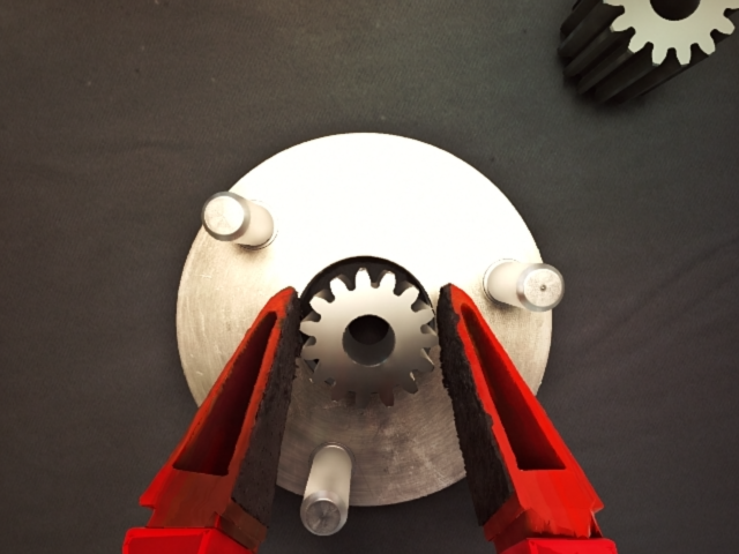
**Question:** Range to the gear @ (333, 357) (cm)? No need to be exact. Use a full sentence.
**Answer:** Measured from the camera, the gear @ (333, 357) is 10 cm away.

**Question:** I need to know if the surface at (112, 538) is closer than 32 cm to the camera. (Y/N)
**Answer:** Y

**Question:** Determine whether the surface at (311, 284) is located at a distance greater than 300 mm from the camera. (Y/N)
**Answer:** N

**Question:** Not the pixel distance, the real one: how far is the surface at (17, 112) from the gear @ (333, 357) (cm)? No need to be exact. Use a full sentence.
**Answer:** The Euclidean distance from the surface at (17, 112) to the gear @ (333, 357) measures 15 cm.

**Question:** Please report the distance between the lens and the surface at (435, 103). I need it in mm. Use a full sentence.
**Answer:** The range from the camera to the surface at (435, 103) is 126 mm.

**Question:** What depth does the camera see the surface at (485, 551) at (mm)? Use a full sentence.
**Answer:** The surface at (485, 551) sits 135 mm from the camera.

